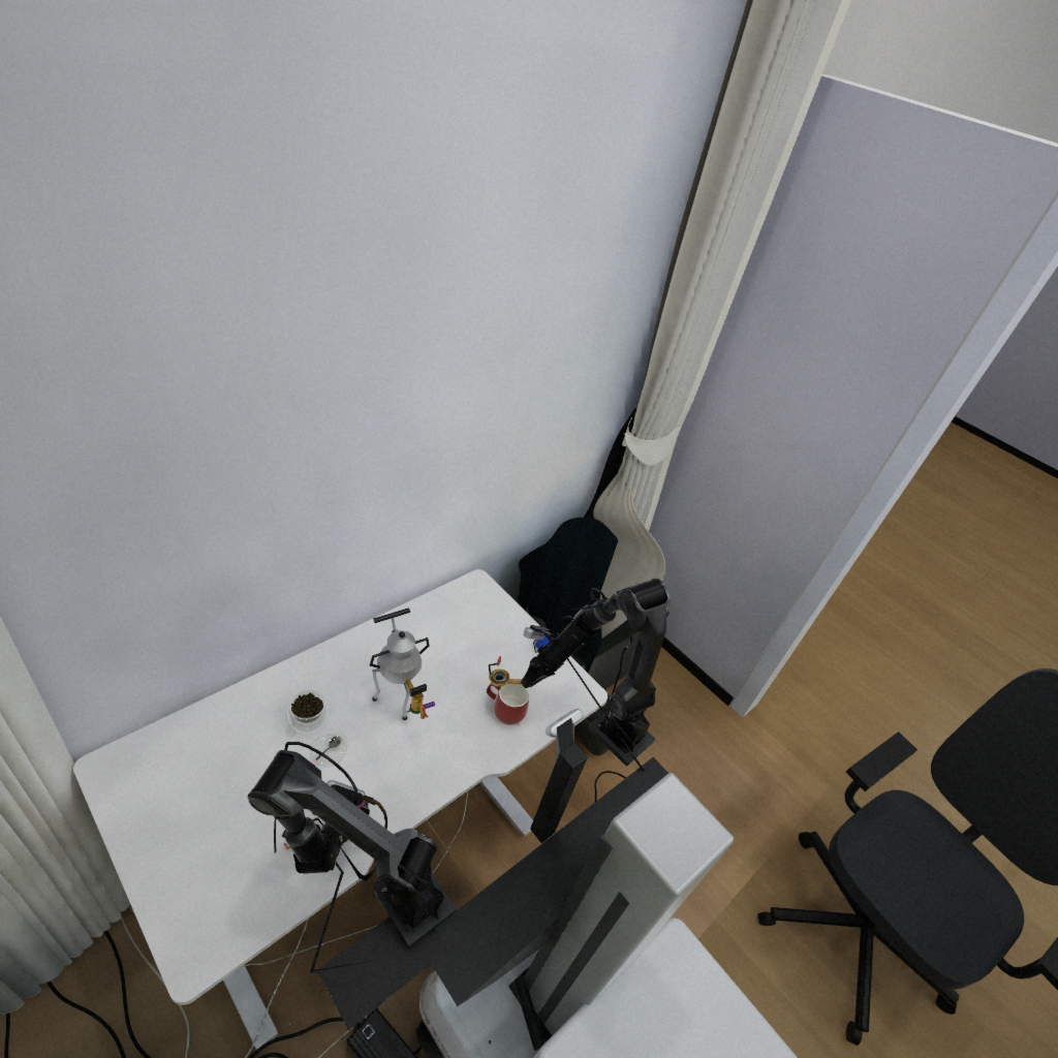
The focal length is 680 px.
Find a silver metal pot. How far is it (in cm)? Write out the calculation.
Position in the image: (394, 656)
Endpoints: (371, 660), (421, 665)
Apparent size = √((421 − 371)² + (665 − 660)²) = 50 px
True size ≈ 12.6 cm
Distance from the camera = focal length × true size / apparent size = 680 × 12.6 / 50 = 171.4 cm
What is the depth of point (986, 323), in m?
1.787
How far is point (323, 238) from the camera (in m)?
1.234
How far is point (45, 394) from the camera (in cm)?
108.2
